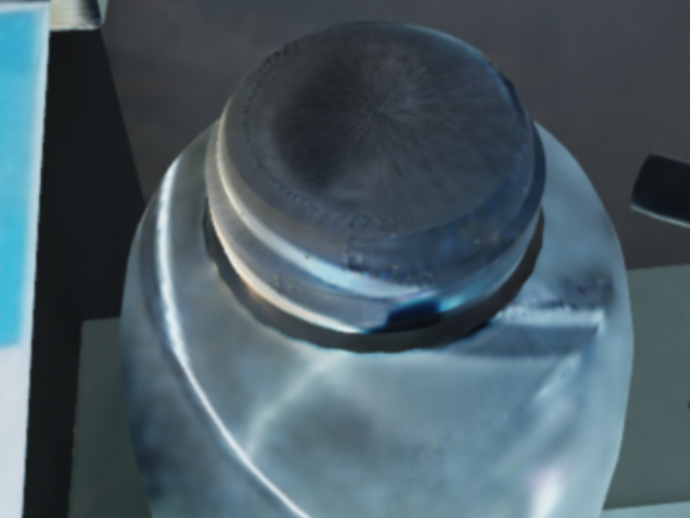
### I'd like to know how much farther the surface at (80, 38) is than the surface at (322, 330) from where the camera is. Give it in inches.
17.5in

### So how far away from us is the surface at (650, 322) in this picture? Give it in inches.
18.6in

### What's the camera's distance to the surface at (410, 146)? Give it in inches.
8.8in

### Along the viewing direction, how far away is the surface at (71, 242)? Give it in inches.
23.5in

### Tell me how far into the scene the surface at (63, 322) sits, measured from the camera. Give it in inches.
22.0in

